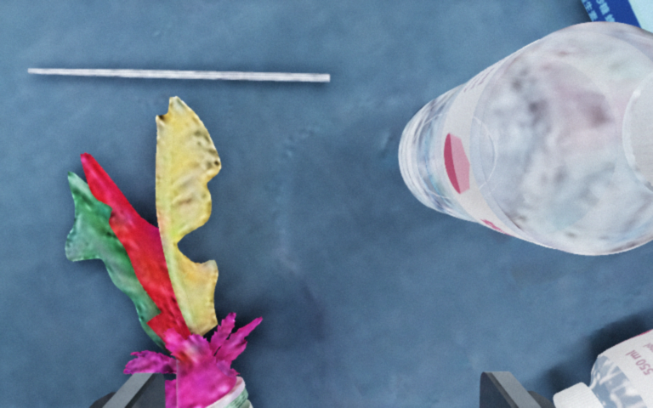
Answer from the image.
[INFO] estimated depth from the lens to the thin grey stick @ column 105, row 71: 12 in
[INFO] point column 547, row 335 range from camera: 12 in
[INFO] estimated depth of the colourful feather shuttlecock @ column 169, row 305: 11 in
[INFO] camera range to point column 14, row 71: 12 in
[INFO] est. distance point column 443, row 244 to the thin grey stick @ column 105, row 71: 9 in
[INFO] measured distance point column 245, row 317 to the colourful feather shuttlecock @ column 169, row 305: 2 in
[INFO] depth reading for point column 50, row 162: 12 in
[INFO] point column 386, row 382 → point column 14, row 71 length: 11 in
